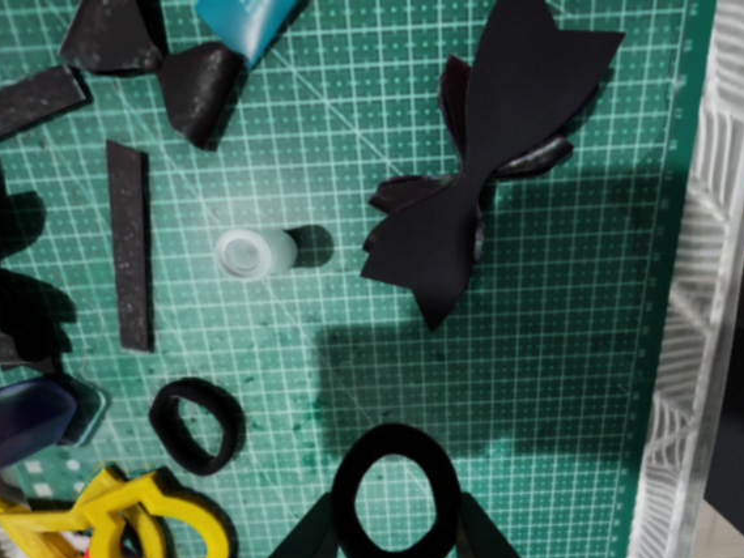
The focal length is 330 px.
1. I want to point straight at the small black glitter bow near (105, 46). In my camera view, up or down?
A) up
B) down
A
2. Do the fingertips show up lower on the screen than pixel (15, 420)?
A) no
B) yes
B
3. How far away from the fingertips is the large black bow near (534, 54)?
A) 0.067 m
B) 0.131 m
B
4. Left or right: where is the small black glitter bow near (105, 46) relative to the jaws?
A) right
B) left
B
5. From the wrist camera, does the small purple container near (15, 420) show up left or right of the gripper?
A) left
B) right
A
